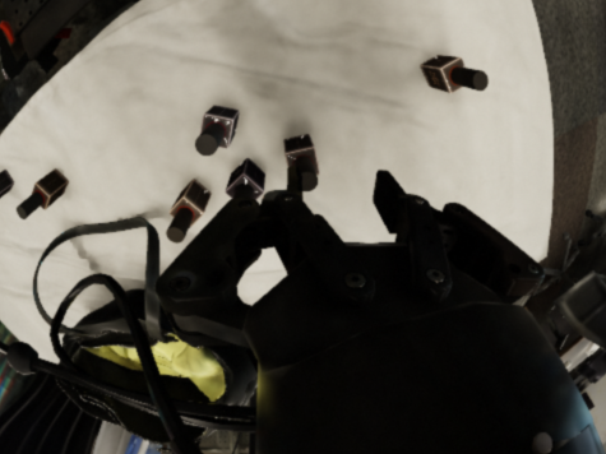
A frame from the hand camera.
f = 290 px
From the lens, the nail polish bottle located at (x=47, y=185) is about 0.240 metres away.
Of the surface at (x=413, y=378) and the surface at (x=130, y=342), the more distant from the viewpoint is the surface at (x=130, y=342).
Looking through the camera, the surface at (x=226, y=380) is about 0.287 metres away.
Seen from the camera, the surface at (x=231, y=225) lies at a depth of 0.103 metres.
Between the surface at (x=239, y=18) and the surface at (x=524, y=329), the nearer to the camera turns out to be the surface at (x=524, y=329).
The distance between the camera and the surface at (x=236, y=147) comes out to 0.274 metres.
